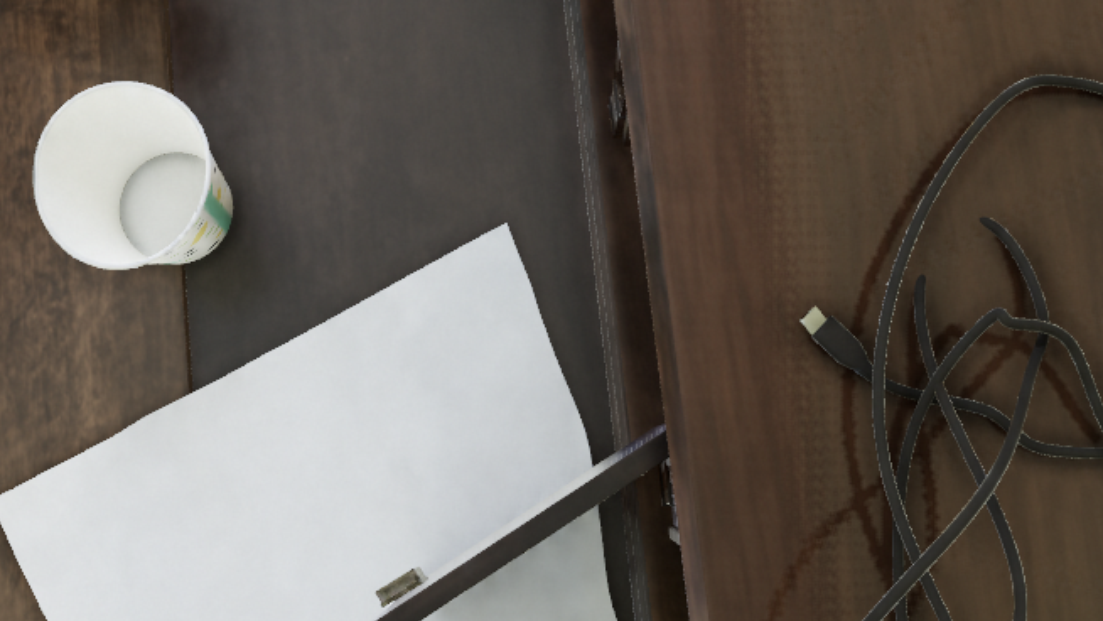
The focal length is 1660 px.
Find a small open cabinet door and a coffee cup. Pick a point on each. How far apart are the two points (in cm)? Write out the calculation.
Small open cabinet door: at (587, 486), depth ≈ 64.8 cm
Coffee cup: at (164, 205), depth ≈ 89.8 cm
Gap across the image ≈ 23.8 cm
Depth gap = 89.8 − 64.8 = 25.0 cm
Total distance = √(gap across the image² + depth gap²) = √(23.8² + 25.0²) = 34.5 cm
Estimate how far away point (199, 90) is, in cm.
92.0
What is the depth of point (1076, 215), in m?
0.642
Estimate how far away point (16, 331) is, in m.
0.897
